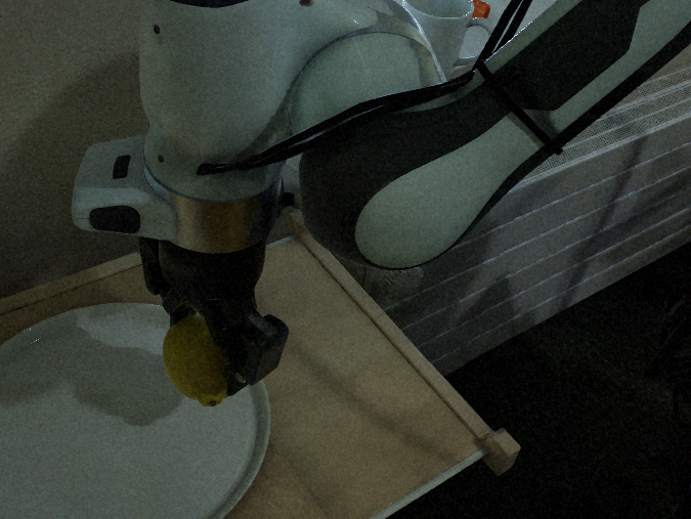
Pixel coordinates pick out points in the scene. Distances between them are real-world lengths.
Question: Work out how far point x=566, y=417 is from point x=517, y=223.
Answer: About 0.57 meters apart.

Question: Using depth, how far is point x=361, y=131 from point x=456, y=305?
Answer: Close to 0.98 meters.

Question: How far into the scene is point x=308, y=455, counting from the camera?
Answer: Looks like 0.76 meters.

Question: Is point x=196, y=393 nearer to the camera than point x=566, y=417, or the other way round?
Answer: That's point x=196, y=393.

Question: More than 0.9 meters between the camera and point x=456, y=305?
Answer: Yes.

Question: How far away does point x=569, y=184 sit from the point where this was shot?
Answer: Point x=569, y=184 sits about 1.33 meters away.

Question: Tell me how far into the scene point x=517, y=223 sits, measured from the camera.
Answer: I'd estimate 1.30 meters.

